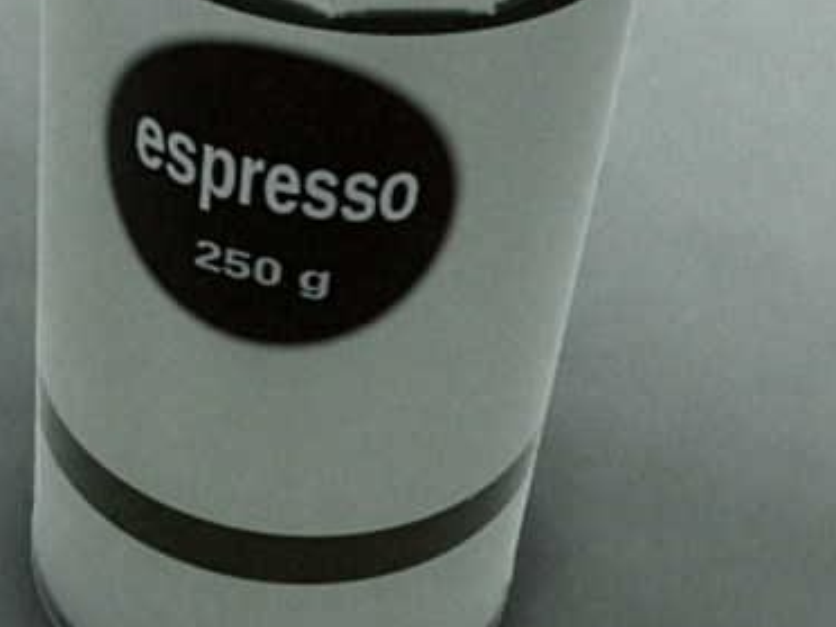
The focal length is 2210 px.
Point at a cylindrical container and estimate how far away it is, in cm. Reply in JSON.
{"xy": [410, 104], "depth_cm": 24.1}
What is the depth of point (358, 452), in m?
0.276
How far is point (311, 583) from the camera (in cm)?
29.1
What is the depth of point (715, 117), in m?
0.438
